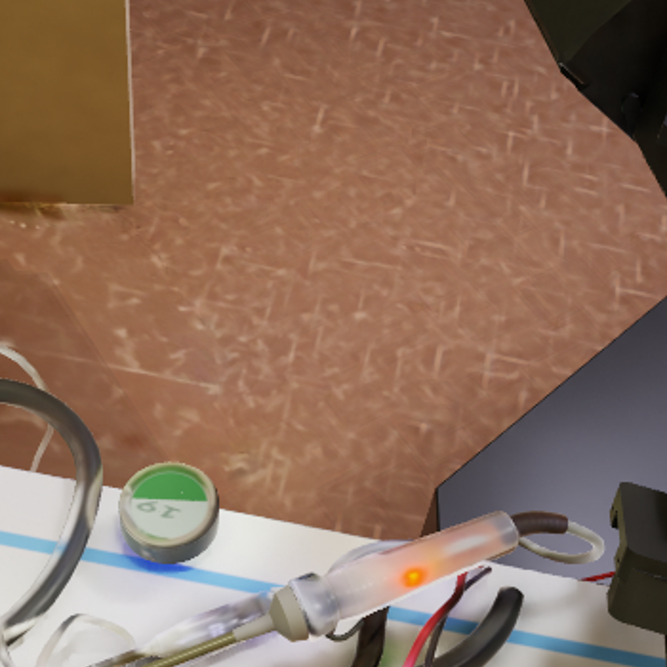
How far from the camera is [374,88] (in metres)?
2.104

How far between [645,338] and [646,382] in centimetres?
6.9

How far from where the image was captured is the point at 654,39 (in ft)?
1.765

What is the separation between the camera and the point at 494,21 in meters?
2.266

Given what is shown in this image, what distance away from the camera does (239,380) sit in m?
1.673

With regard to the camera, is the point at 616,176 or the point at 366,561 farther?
the point at 616,176

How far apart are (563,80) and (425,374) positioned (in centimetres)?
74.8

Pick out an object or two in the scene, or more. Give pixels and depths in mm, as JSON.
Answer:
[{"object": "short round cylinder", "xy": [189, 519], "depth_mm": 595}]

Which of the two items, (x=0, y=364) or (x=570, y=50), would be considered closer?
(x=570, y=50)

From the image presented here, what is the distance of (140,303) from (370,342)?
0.336 m

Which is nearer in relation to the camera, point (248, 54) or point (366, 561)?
point (366, 561)

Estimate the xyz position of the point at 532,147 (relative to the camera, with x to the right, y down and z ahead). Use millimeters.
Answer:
(340, -316, 2052)

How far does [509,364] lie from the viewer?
5.714ft

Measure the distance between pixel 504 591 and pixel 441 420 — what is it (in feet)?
3.497

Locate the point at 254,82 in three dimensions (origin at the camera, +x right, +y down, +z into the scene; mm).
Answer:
(-134, -426, 2078)

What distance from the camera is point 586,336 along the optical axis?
5.882 ft

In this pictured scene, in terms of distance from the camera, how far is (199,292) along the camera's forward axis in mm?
1767

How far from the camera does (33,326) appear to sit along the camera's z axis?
1.695 meters
